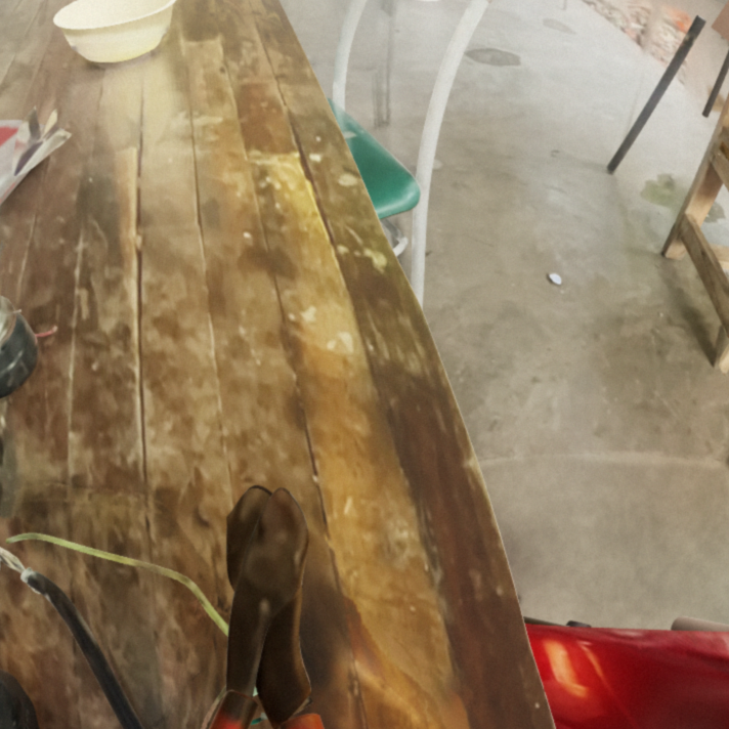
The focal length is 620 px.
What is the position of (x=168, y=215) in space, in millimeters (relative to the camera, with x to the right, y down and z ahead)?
(-136, -108, 413)

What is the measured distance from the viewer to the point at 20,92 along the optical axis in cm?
53.3

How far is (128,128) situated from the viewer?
19.09 inches

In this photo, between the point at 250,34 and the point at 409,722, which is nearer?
the point at 409,722

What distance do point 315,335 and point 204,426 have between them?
0.086 m

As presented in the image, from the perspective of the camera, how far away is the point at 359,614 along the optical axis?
0.260 meters

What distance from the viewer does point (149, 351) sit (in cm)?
33.8

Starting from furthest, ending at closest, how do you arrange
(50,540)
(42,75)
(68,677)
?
1. (42,75)
2. (50,540)
3. (68,677)

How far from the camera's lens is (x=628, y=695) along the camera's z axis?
1.500 feet

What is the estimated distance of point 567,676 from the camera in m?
0.495

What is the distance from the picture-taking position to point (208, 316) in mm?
358

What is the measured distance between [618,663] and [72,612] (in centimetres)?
46.9

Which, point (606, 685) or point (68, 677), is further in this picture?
point (606, 685)

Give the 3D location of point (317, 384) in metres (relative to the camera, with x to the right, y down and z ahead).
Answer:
(-0.025, 0.011, 0.335)

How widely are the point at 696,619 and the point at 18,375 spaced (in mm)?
751

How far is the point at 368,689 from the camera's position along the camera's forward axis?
240 mm

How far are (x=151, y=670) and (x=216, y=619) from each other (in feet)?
0.145
